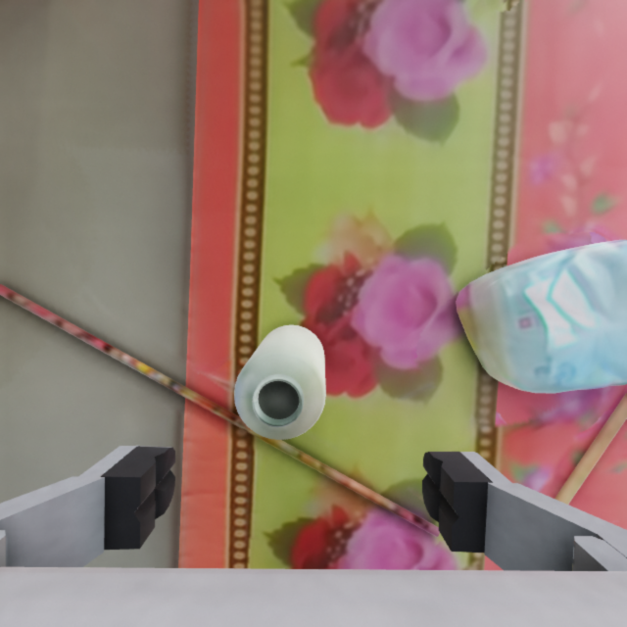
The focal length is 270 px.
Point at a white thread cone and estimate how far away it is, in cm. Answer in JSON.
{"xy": [287, 361], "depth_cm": 13.8}
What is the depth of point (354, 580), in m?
0.034
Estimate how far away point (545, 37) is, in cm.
23.9
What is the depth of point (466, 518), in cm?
6.8
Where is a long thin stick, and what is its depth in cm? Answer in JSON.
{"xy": [611, 425], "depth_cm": 24.5}
